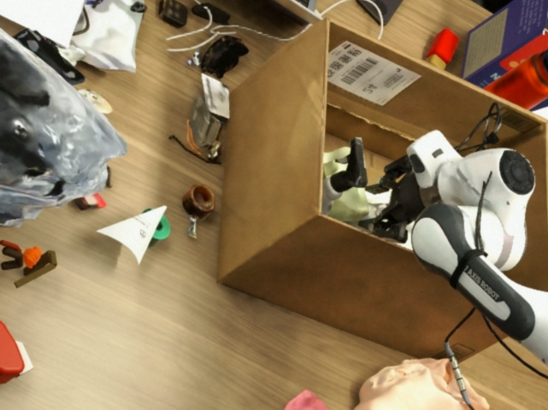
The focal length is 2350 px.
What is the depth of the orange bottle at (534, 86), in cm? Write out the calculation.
Actual size ≈ 8.7 cm
Edge pixels: (532, 55), (536, 105)
Size in pixels = √((536 - 532)² + (105 - 55)²) = 50 px
Depth = focal length · actual size / size in pixels = 2350 · 8.7 / 50 = 408.9 cm
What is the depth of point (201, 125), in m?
3.699
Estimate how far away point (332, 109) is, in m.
3.807
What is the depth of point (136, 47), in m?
3.704
